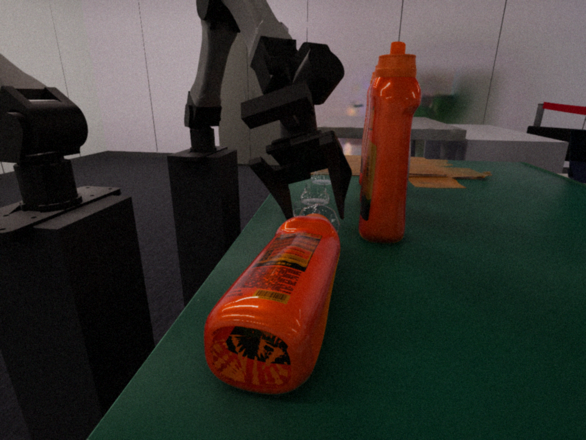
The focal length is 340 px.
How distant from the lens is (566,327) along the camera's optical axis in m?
0.34

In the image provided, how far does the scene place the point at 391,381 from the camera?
0.27 metres

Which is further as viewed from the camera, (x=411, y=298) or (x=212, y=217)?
(x=212, y=217)

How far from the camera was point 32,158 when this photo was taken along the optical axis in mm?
417

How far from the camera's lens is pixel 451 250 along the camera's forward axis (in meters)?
0.51

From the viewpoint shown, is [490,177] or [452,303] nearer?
[452,303]

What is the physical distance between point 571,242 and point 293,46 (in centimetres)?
53.9

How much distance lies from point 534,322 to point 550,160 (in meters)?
1.95

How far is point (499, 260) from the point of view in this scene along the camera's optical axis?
477 mm

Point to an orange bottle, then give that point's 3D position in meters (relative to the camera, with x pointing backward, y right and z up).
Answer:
(245, 354), at (-0.243, -0.033, -0.095)

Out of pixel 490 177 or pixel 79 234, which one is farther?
pixel 490 177

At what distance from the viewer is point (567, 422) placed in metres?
0.24

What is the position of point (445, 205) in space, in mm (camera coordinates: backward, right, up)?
(-716, 318, 29)

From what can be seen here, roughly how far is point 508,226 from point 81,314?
678 millimetres

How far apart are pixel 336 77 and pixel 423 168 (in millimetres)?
689

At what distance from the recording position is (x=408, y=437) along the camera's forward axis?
229 mm

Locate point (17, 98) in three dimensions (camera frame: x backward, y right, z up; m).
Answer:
(-0.387, -0.310, 0.136)

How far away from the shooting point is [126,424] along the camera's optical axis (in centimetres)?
23.7
